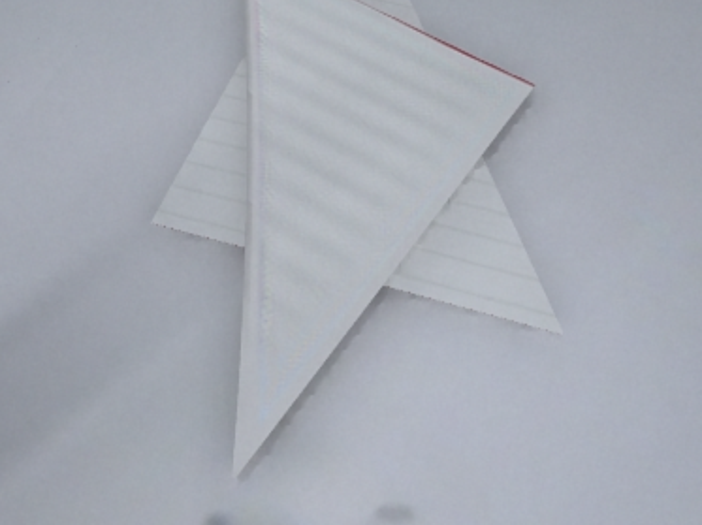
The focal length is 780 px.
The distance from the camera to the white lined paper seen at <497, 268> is 16.2 centimetres.
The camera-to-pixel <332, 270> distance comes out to 16.0 centimetres.
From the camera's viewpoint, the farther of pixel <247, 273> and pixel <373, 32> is pixel <373, 32>.
